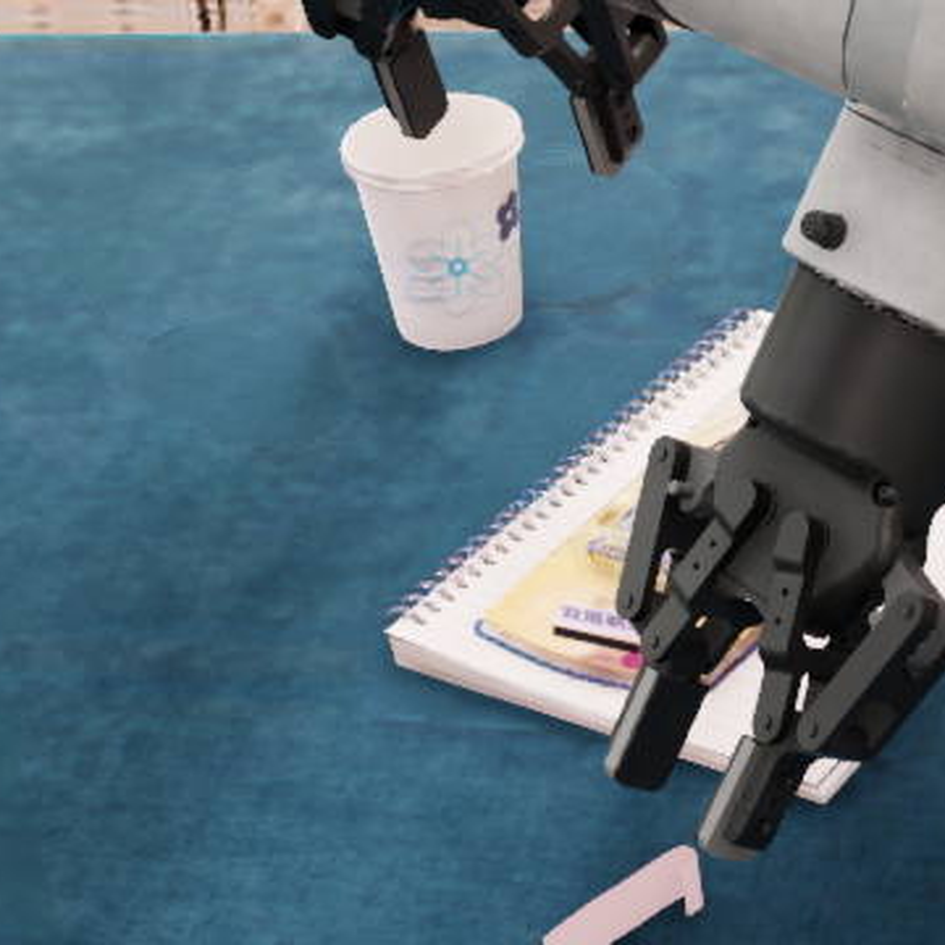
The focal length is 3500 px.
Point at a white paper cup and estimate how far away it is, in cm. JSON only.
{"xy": [463, 255], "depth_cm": 139.4}
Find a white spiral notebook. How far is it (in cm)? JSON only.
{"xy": [476, 665], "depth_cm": 121.0}
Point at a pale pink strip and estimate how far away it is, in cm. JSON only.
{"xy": [618, 909], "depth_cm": 109.3}
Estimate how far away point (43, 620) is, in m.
1.289
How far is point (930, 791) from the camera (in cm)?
114.2
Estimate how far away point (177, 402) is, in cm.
141.1
